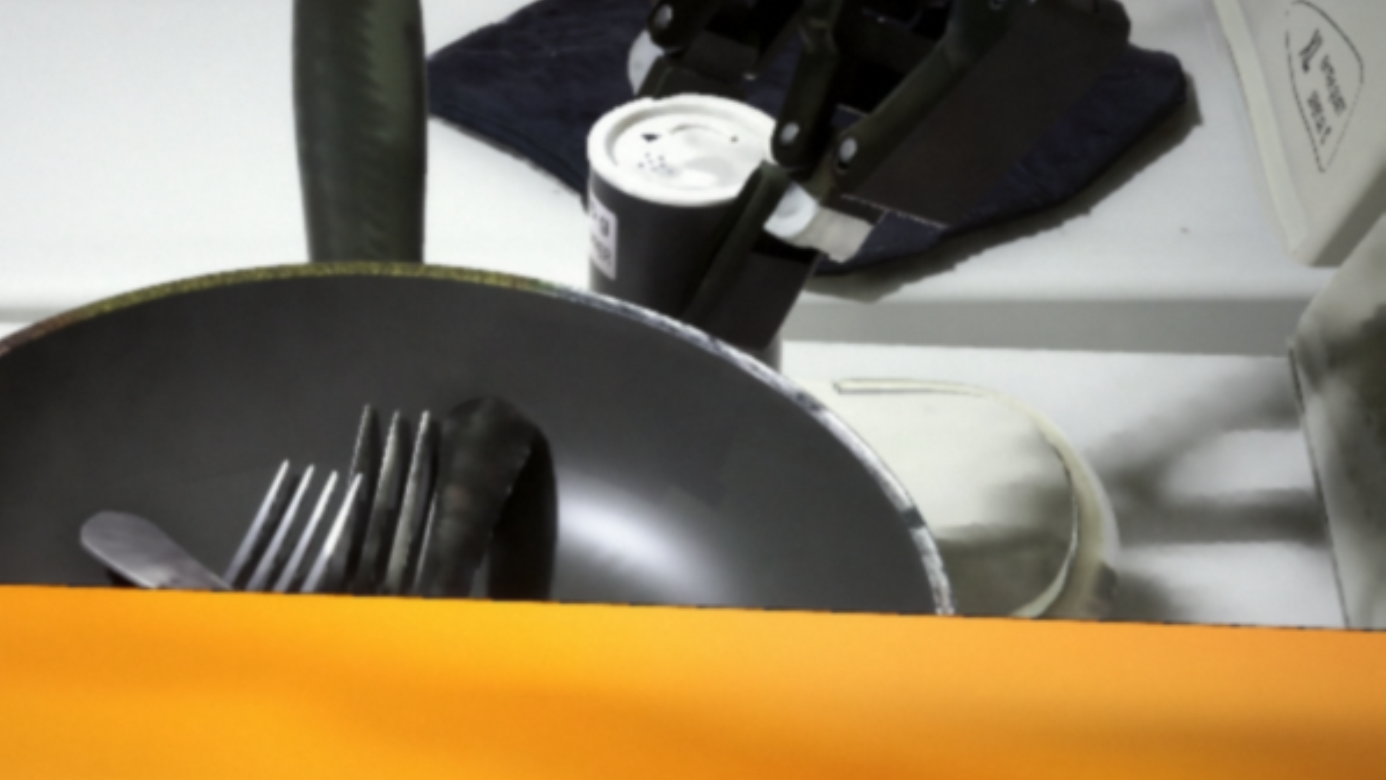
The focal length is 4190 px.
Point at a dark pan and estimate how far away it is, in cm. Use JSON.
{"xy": [347, 128], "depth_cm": 86.6}
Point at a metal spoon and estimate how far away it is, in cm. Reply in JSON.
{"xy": [117, 546], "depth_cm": 77.2}
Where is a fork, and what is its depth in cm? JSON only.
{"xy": [384, 488], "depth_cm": 79.0}
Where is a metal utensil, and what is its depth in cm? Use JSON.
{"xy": [481, 465], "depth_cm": 78.1}
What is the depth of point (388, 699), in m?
0.449
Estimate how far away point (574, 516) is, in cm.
78.9
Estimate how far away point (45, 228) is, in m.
1.075
